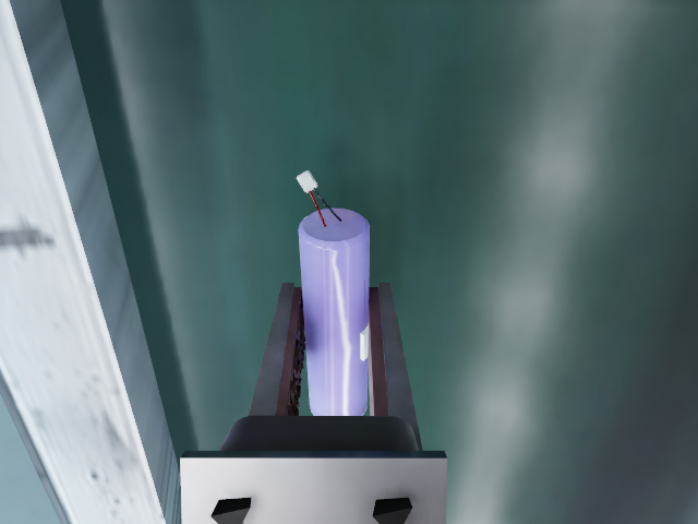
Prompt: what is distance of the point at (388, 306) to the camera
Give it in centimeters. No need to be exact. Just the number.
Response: 17

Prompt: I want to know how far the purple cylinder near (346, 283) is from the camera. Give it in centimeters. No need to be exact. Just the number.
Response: 16

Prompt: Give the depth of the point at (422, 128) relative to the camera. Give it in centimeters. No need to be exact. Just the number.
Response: 19

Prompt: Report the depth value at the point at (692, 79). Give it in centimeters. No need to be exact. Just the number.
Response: 19

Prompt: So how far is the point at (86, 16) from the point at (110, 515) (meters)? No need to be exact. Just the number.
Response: 0.17

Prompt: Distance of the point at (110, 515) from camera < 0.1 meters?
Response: no

